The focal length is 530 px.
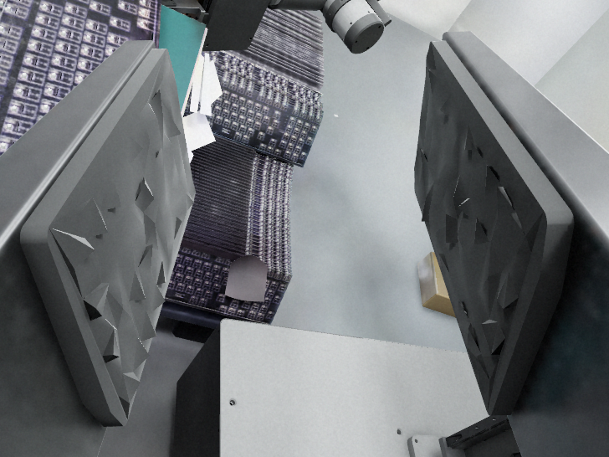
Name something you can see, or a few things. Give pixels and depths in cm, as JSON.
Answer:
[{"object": "paper slip", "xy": [244, 274], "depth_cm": 103.0}]

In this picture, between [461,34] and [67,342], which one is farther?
[461,34]

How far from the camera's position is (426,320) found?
1.584 metres

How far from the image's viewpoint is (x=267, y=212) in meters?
1.156

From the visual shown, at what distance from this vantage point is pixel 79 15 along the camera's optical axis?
480 millimetres

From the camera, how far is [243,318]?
108.4cm

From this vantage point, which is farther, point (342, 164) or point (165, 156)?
point (342, 164)

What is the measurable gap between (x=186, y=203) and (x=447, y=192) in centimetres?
3.8

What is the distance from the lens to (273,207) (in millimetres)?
1165

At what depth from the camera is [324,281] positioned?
1491 millimetres

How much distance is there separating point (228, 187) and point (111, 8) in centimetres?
61.7

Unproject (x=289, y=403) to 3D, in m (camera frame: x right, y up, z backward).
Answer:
(-0.025, -0.287, -0.856)

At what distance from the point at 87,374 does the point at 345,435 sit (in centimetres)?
89.1

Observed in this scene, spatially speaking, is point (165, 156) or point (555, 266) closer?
point (555, 266)

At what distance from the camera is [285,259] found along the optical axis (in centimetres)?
108.9

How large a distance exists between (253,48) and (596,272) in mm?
1302

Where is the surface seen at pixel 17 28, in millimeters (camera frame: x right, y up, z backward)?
(-232, 161, -436)

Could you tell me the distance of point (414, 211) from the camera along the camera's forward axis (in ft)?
6.203
